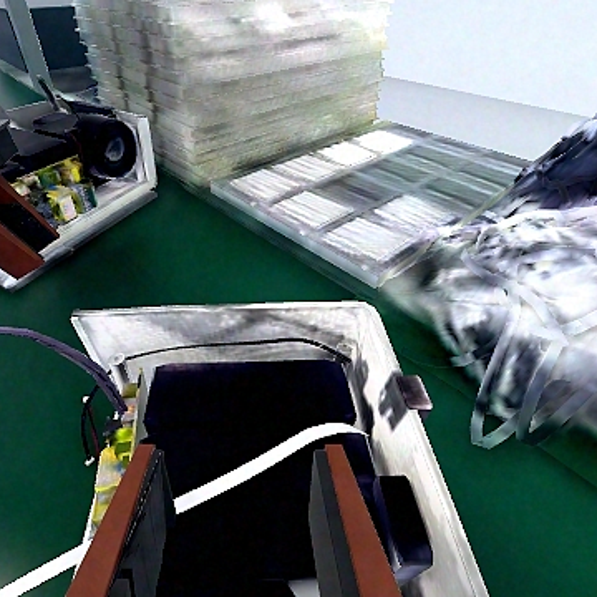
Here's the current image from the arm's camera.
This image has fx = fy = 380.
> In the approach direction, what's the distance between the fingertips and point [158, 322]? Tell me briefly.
13.1 centimeters more.
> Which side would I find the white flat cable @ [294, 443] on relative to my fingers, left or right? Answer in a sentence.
For the white flat cable @ [294, 443], it's right.
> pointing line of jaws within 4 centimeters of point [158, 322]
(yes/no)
no
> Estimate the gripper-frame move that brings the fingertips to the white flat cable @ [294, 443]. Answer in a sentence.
You'd move 2.1 centimeters to the right, 3.6 centimeters down and 5.1 centimeters forward.
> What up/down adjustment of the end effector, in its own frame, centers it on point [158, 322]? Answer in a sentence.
The up/down move of the end effector in its own frame that lines it up with point [158, 322] is 1.8 centimeters down.
